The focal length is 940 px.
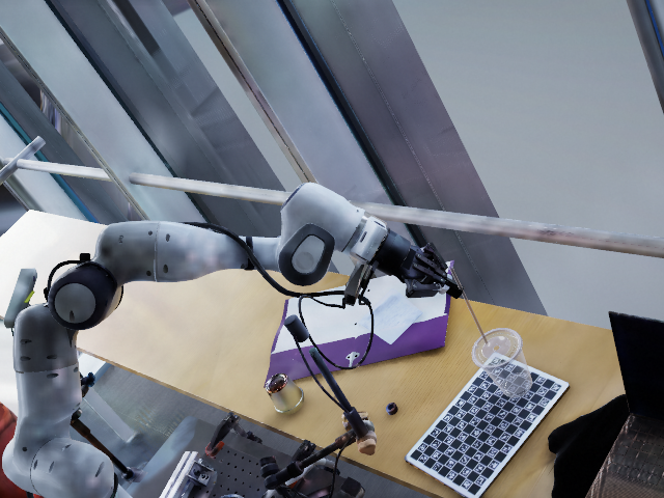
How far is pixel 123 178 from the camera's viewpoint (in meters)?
3.057

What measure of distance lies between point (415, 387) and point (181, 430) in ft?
2.020

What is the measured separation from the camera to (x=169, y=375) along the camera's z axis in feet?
8.098

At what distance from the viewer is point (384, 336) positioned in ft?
7.111

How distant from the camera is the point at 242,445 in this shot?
2128mm

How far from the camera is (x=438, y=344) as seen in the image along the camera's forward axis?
2059 millimetres

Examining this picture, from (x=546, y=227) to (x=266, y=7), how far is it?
780 mm

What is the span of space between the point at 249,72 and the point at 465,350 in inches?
30.24

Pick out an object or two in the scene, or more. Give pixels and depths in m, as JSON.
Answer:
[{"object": "metal cup", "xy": [283, 392], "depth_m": 2.103}, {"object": "checkerboard calibration board", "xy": [474, 435], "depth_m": 1.830}, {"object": "paper slip", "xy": [390, 315], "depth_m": 2.213}, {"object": "clear plastic cup", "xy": [518, 382], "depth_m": 1.818}]

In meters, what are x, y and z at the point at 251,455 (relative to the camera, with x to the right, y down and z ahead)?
(-0.176, 0.454, 2.070)

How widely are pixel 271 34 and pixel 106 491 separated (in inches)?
41.07

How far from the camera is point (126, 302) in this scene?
2.849m

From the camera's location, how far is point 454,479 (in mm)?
1776

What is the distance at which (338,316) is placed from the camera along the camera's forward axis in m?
2.306

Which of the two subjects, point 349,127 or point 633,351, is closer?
point 633,351

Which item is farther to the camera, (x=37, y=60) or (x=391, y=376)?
(x=37, y=60)

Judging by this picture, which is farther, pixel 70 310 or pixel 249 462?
pixel 249 462

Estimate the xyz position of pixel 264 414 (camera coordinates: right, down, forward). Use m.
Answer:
(-0.157, 0.382, 2.179)
